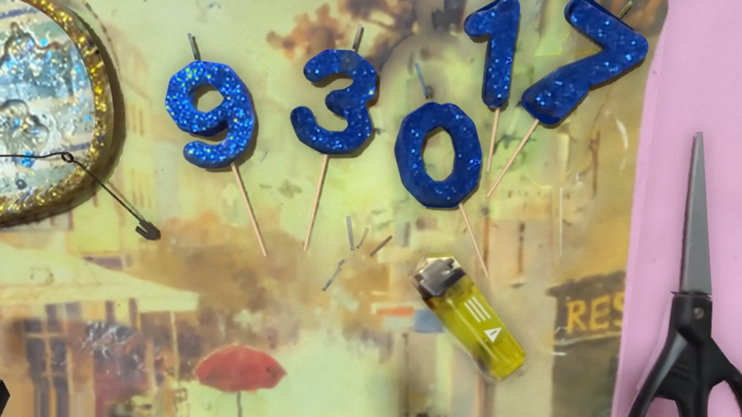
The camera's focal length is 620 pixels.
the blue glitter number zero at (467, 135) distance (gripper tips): 23.7 cm.
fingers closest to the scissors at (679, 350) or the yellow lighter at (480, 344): The yellow lighter.
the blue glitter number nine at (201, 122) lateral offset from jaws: Left by 8.9 cm.
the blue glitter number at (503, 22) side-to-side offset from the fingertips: Right by 6.2 cm.
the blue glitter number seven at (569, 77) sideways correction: Right by 9.6 cm.
